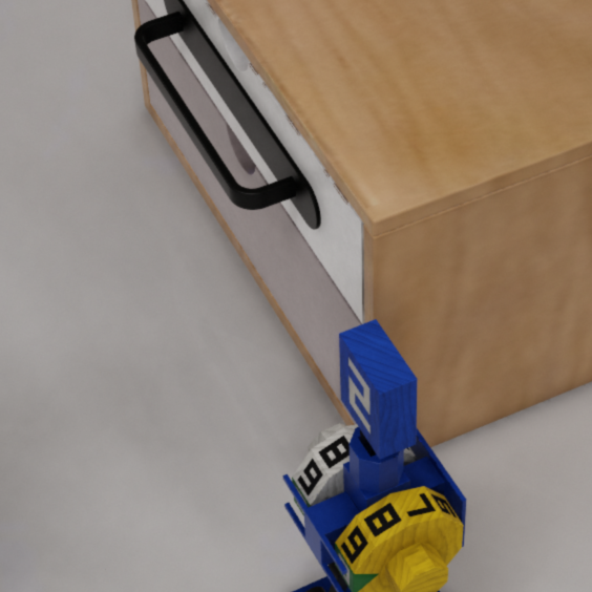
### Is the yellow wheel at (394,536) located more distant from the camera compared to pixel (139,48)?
No.

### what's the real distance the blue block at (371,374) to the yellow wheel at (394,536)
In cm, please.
The direct distance between the blue block at (371,374) and the yellow wheel at (394,536) works out to 9.6 cm.

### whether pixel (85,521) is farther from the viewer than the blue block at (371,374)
Yes.

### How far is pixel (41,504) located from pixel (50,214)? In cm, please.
From pixel (41,504) to pixel (50,214) it is 23.0 cm.

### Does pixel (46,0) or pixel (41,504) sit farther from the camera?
Of pixel (46,0) and pixel (41,504), the more remote from the camera is pixel (46,0).

